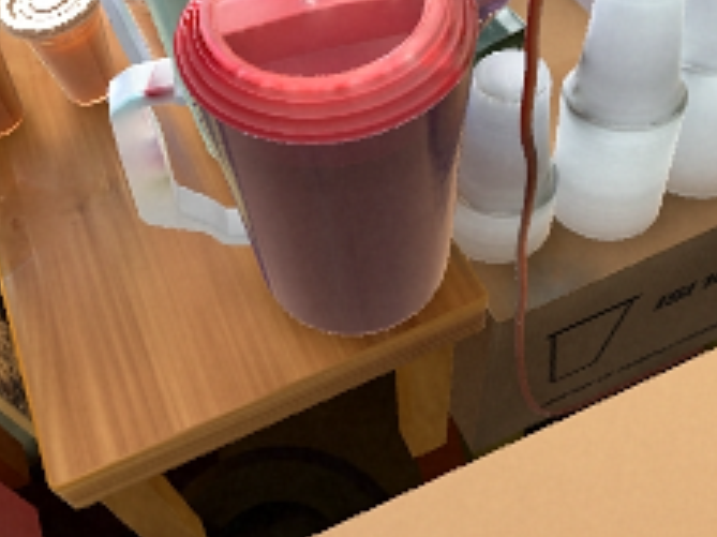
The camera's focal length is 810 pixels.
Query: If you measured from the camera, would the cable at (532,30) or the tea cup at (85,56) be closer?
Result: cable
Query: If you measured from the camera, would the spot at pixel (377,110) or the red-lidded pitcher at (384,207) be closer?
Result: spot at pixel (377,110)
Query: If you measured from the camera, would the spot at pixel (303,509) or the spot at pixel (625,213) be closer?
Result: spot at pixel (625,213)
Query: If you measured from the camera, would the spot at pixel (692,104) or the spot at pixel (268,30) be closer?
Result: spot at pixel (268,30)
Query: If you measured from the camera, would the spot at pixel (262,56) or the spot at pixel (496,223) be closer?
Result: spot at pixel (262,56)
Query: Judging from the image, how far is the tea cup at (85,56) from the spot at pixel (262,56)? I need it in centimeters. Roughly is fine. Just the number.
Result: 34
